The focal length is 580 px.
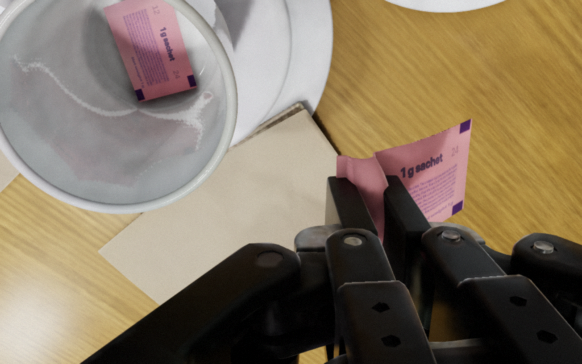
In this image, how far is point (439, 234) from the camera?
5.05 inches

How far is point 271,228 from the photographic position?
0.382 meters

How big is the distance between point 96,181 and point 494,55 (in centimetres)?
24.3

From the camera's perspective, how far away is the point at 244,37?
32.3cm

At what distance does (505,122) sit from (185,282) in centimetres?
23.3

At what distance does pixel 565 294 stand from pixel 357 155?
0.245 meters

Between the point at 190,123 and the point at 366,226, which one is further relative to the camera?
the point at 190,123

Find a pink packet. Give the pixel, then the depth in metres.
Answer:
(143,25), 0.307 metres

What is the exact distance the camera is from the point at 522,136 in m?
0.373

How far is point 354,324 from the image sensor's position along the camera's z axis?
9.1 centimetres

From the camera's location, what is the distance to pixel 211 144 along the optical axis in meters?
0.233

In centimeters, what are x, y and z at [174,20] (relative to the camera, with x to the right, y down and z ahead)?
(-6.1, -8.5, 30.8)

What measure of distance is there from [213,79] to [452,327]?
22.6cm

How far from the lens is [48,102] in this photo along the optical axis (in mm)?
253

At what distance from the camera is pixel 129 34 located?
309 millimetres

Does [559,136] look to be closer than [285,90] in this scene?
No

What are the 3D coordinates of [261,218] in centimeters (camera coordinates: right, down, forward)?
(-1.9, 2.4, 37.8)
